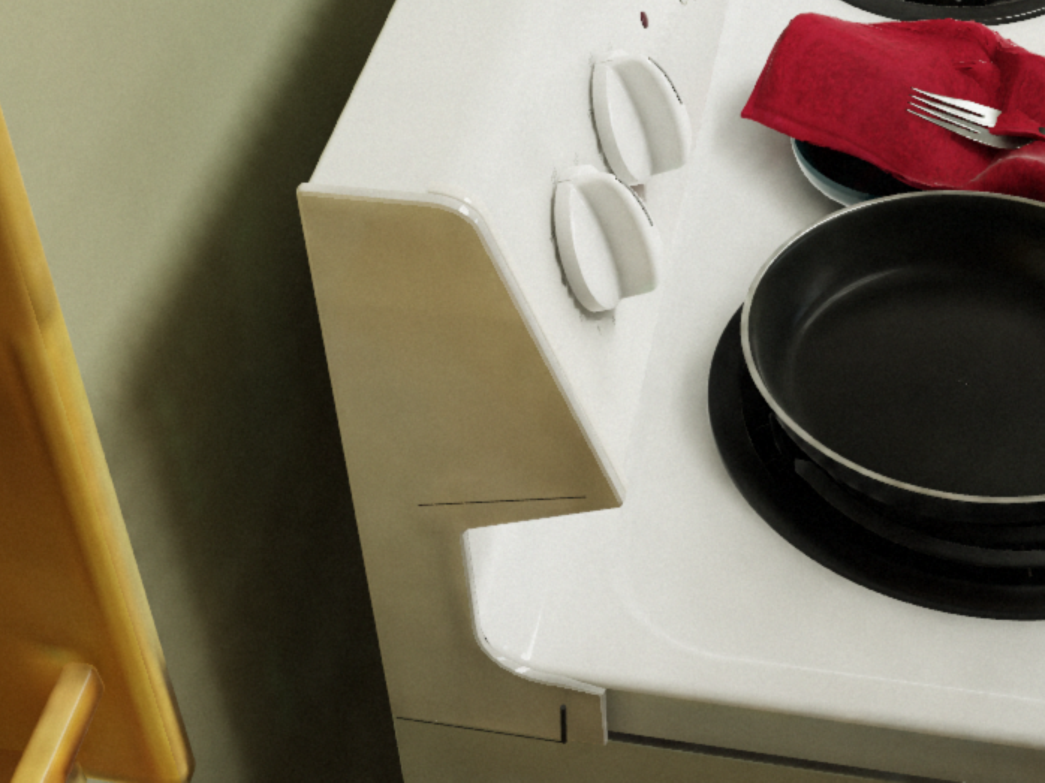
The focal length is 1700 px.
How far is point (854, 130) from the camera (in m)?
0.895
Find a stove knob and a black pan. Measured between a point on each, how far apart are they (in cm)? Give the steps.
Stove knob: at (641, 141), depth ≈ 64.5 cm
Black pan: at (939, 388), depth ≈ 78.0 cm
Difference across the image ≈ 17.5 cm
Depth difference = 78.0 - 64.5 = 13.5 cm
Total distance = √(difference across the image² + depth difference²) = √(17.5² + 13.5²) = 22.1 cm
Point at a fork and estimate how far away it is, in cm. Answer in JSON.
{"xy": [1008, 144], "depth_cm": 90.3}
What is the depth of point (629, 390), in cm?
62.4
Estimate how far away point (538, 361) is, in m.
0.561
